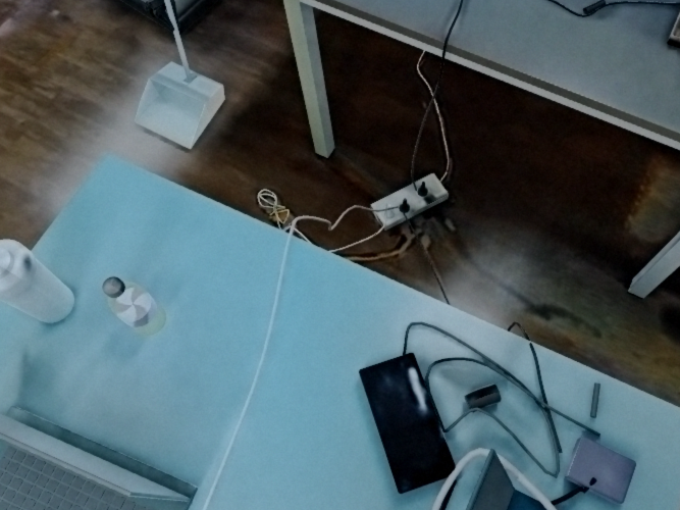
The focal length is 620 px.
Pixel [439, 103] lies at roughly 224 cm from the camera.
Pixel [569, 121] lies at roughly 218 cm from the camera.
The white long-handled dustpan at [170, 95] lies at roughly 230 cm from the camera.
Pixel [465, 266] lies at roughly 198 cm from the camera.
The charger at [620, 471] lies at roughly 96 cm from the camera.
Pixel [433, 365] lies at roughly 108 cm from the camera.
